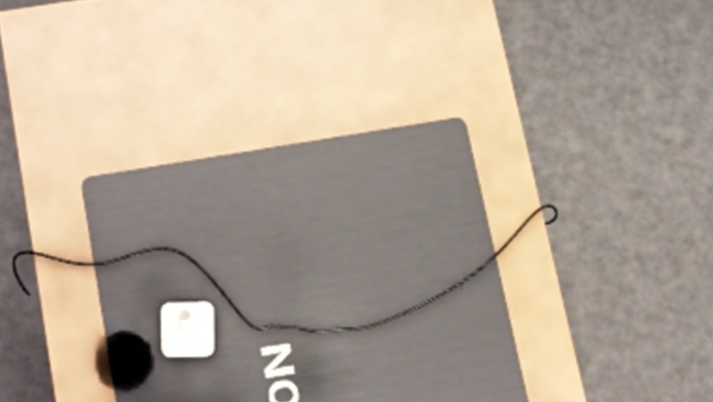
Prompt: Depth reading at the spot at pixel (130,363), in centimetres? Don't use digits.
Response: Two hundred forty-six centimetres

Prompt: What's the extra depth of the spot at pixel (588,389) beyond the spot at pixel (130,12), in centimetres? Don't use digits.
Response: Sixty-seven centimetres

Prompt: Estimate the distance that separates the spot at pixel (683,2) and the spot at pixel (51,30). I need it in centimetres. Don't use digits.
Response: One hundred forty-three centimetres

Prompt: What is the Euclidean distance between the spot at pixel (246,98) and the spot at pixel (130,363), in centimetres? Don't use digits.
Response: Forty-two centimetres

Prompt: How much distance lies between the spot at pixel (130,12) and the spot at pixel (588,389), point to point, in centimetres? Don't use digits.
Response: One hundred eighteen centimetres

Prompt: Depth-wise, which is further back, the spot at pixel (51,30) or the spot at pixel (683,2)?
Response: The spot at pixel (683,2)

